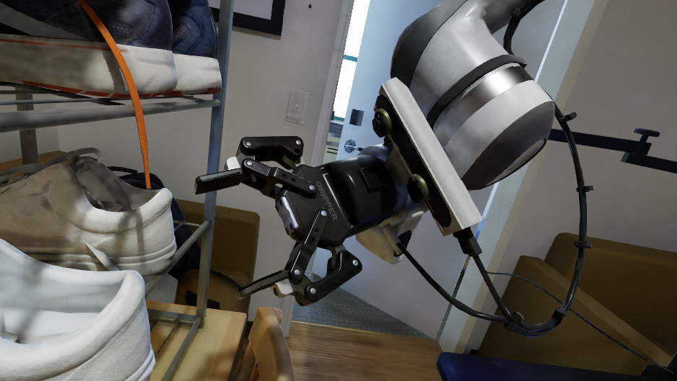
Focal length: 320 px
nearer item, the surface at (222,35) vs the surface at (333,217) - the surface at (333,217)
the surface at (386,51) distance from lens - 1801 mm
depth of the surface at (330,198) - 297 mm
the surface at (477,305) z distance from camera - 1595 mm
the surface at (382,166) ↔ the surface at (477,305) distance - 1561 mm
